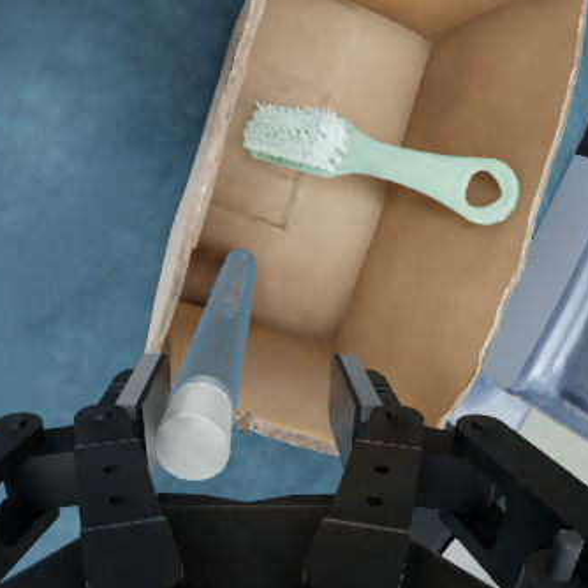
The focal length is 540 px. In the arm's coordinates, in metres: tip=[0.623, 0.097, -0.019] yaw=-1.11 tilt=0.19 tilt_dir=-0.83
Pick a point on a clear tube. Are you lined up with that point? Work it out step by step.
Clear tube: at (205, 356)
Spot straight below the gripper: (239, 367)
Gap right in the picture ≈ -0.012 m
Gap up in the picture ≈ 0.006 m
Picture right, in the arm's axes = (cos(yaw), sin(yaw)) = (cos(-1.11), sin(-1.11)) = (0.445, -0.896)
Picture up, in the arm's axes = (-sin(yaw), cos(yaw)) = (0.896, 0.445)
Move = gap right × picture right + gap up × picture up = -0.012 × (0.445, -0.896) + 0.006 × (0.896, 0.445) = (0.000, 0.013) m
Target = tip + move = (0.623, 0.097) + (0.000, 0.013) = (0.623, 0.110) m
Distance to move = √(0.000² + 0.013²) = 0.013 m
Lined up (within 0.02 m)? 0.013 < 0.02, so yes
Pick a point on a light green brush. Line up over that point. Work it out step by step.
Light green brush: at (338, 155)
Spot straight below the gripper: (239, 367)
Gap right in the picture ≈ 0.069 m
Gap up in the picture ≈ 0.074 m
Picture right, in the arm's axes = (cos(yaw), sin(yaw)) = (cos(-1.11), sin(-1.11)) = (0.445, -0.896)
Picture up, in the arm's axes = (-sin(yaw), cos(yaw)) = (0.896, 0.445)
Move = gap right × picture right + gap up × picture up = 0.069 × (0.445, -0.896) + 0.074 × (0.896, 0.445) = (0.097, -0.029) m
Target = tip + move = (0.623, 0.097) + (0.097, -0.029) = (0.720, 0.068) m
Distance to move = √(0.097² + (-0.029)²) = 0.101 m
Already lined up (within 0.02 m)? 0.101 ≥ 0.02, so no
